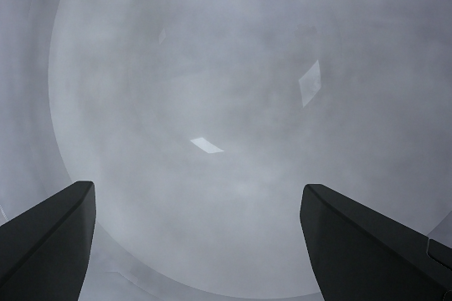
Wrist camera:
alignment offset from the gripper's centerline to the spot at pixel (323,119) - right by 0.084 m, down by 0.034 m
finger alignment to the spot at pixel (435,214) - right by 0.107 m, down by 0.046 m
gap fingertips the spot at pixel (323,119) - 0.177 m
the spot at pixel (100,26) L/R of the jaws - left
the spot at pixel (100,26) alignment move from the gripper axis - left by 0.041 m, up by 0.026 m
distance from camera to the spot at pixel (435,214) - 0.194 m
